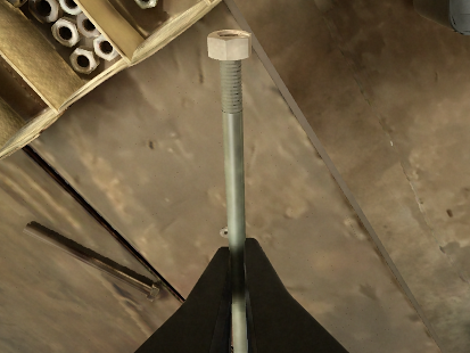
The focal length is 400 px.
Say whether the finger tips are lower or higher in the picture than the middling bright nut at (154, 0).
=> Lower.
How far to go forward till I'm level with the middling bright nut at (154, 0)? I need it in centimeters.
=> 12.3 centimeters.
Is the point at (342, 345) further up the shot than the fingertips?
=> No.
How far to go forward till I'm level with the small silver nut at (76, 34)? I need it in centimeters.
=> 12.3 centimeters.
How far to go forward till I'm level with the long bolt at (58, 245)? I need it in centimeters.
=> 12.5 centimeters.
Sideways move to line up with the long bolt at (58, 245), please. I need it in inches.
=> 4.9 inches left.
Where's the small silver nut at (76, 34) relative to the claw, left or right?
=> Left.
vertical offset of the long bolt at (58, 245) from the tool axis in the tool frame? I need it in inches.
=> 4.0 inches down.
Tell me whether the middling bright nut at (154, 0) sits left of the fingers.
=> Yes.
